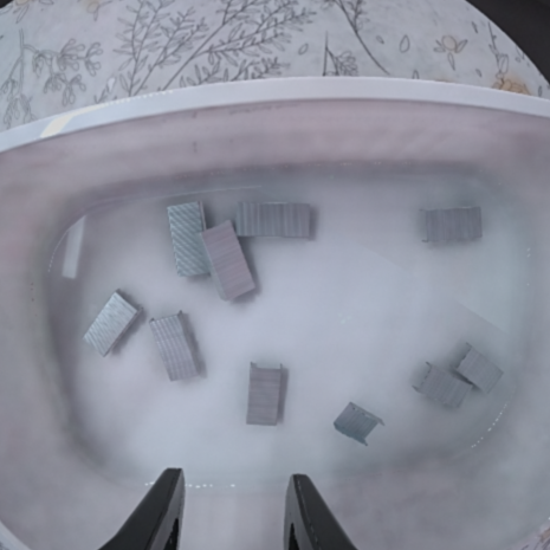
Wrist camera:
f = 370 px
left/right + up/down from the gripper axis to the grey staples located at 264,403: Right by 0.4 in / down by 0.4 in
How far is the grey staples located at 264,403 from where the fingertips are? 2.1 in
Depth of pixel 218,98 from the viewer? 2.7 in
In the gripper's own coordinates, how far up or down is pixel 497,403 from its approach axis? Down by 0.9 in
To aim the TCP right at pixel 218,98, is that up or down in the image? Up
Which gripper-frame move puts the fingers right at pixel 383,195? Right by 2.2 in / up by 2.8 in / forward by 2.9 in
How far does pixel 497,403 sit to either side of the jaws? Right by 5.0 in
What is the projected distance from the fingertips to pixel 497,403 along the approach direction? 2.1 in
